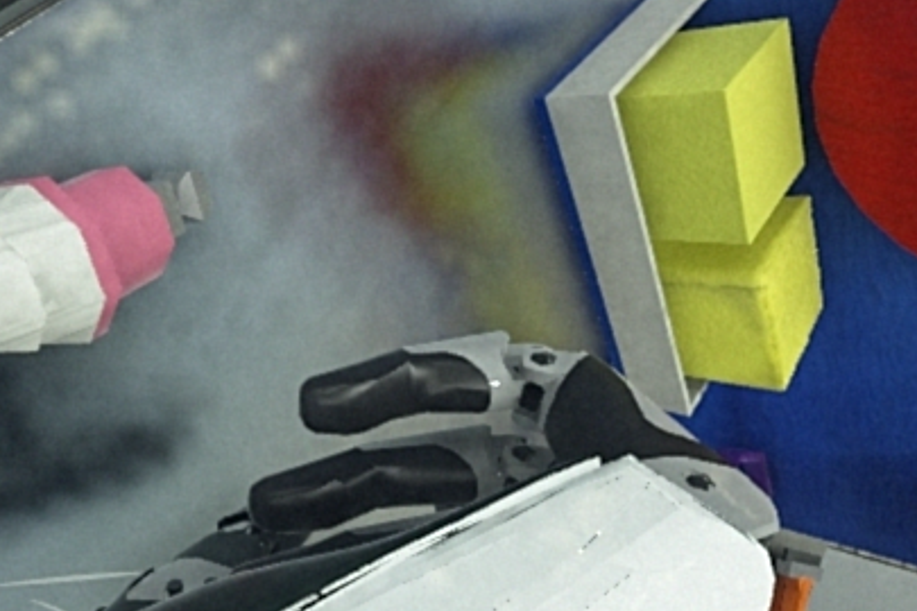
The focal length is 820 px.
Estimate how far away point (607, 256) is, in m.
0.319
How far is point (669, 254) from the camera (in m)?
0.333
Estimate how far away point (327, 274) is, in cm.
23.3
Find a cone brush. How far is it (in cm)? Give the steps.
Pixel: (62, 236)
Edges: (26, 178), (50, 343)
Apparent size = √((50 − 26)² + (343 − 178)²) = 167 px
True size ≈ 3.0 cm
Distance = focal length × true size ÷ apparent size = 820 × 3.0 ÷ 167 = 14.7 cm
